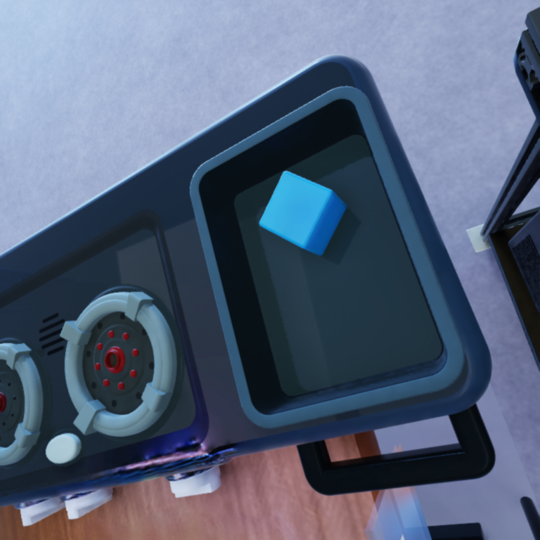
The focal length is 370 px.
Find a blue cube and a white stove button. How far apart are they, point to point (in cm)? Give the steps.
Blue cube: pixel (295, 198), depth ≈ 18.1 cm
White stove button: pixel (57, 451), depth ≈ 23.1 cm
Difference across the image ≈ 20.7 cm
Depth difference = 23.1 - 18.1 = 5.0 cm
Total distance = √(difference across the image² + depth difference²) = √(20.7² + 5.0²) = 21.3 cm
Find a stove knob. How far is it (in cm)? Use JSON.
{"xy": [37, 512], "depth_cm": 25.7}
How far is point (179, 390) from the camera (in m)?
0.20
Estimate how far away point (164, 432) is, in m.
0.20
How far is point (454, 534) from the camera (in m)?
0.73
